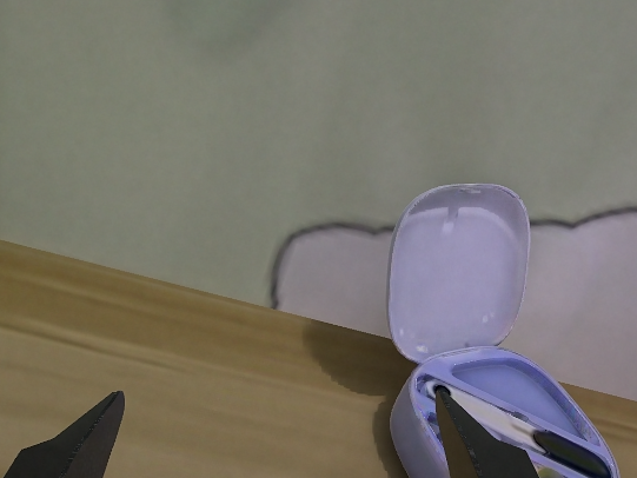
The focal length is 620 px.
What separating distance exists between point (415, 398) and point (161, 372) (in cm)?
15.2

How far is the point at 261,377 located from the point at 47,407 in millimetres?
127

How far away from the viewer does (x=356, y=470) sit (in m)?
0.37

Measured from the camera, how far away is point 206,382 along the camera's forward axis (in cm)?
38.2

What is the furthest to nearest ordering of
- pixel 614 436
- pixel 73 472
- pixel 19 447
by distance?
pixel 614 436 > pixel 19 447 > pixel 73 472

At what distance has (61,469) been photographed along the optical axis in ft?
0.44

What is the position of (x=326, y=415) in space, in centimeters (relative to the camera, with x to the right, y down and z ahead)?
(0.5, 11.0, 39.0)

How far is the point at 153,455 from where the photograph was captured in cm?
33.6

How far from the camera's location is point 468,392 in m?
0.38

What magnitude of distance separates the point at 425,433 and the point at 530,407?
9.1 centimetres

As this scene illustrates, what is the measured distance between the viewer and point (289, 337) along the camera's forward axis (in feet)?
1.41

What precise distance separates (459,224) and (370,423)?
14.0 cm

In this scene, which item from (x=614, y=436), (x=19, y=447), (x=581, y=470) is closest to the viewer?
(x=19, y=447)

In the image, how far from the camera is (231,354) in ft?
1.33

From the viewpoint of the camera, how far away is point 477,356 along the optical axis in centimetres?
41.1

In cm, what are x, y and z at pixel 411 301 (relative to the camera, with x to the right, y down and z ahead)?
(5.9, 4.0, 39.9)

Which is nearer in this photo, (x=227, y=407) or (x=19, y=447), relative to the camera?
(x=19, y=447)

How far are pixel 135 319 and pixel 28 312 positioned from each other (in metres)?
0.06

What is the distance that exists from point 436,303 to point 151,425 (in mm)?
192

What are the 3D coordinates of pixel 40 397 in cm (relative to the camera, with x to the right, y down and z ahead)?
(-15.3, 8.7, 34.2)

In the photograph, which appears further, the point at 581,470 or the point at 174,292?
the point at 174,292

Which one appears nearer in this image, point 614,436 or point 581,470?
point 581,470

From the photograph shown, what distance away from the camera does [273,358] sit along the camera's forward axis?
41.2 centimetres
